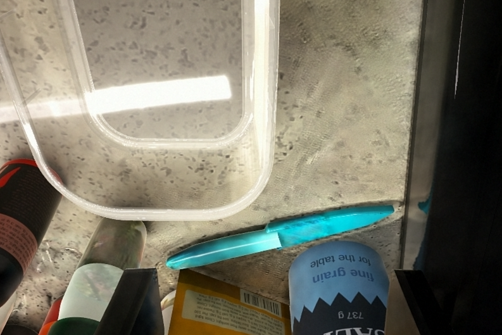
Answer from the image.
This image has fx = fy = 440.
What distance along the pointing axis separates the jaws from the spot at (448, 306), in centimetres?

17.0 cm

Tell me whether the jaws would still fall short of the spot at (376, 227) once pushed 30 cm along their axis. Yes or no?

no

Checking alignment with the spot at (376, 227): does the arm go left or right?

right

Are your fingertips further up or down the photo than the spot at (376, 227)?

down

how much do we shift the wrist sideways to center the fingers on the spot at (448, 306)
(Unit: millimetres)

right by 133 mm

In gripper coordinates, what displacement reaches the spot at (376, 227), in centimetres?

right by 8.6 cm; down by 10.6 cm; forward by 21.7 cm

